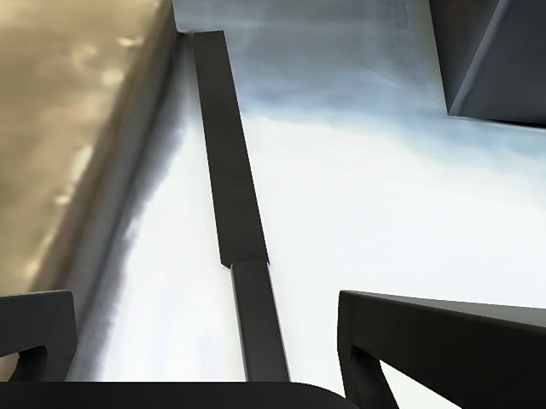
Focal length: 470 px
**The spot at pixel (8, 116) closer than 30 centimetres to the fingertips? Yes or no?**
yes

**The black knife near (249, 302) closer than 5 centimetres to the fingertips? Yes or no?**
no

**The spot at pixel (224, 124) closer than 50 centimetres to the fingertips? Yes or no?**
yes

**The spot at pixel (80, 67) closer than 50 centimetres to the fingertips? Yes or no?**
yes

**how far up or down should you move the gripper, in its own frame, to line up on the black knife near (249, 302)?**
down 4.2 centimetres

